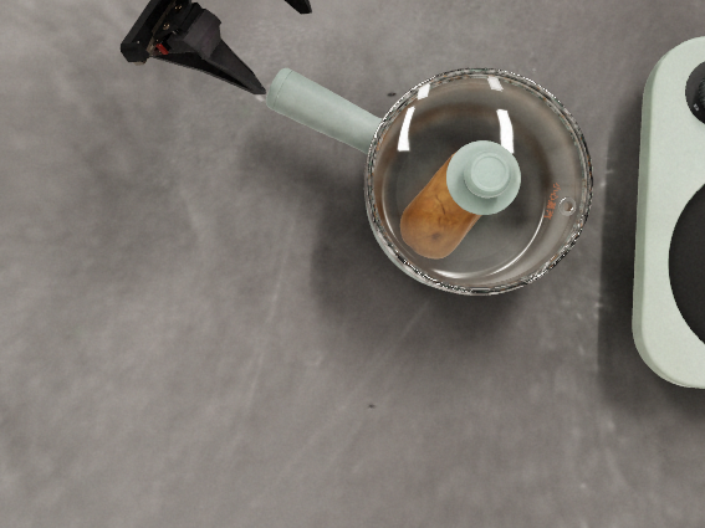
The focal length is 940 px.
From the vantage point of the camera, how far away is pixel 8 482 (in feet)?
2.377

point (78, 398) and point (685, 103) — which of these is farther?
point (78, 398)

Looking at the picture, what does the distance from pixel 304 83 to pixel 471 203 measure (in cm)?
15.0

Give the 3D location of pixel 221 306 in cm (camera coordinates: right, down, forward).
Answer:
(-10.1, 3.3, 73.1)

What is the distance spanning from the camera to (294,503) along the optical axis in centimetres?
72.7

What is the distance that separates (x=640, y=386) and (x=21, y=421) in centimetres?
48.1

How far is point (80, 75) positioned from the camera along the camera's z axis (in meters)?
0.736

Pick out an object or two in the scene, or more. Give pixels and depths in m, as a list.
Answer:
- lid [497,209]: 0.625 m
- green small steamer pot [306,98]: 0.664 m

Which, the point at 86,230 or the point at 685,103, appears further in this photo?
the point at 86,230

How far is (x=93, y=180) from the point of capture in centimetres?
73.3

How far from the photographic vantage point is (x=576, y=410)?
732mm

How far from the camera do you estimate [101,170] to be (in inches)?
28.88

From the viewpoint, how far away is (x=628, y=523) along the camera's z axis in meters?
0.729

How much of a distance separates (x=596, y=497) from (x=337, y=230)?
0.952 ft

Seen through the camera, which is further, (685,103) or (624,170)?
(624,170)

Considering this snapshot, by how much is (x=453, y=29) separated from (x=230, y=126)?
192 millimetres

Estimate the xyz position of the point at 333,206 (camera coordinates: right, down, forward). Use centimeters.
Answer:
(-1.5, -4.5, 73.5)

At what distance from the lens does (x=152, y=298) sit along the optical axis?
2.397ft
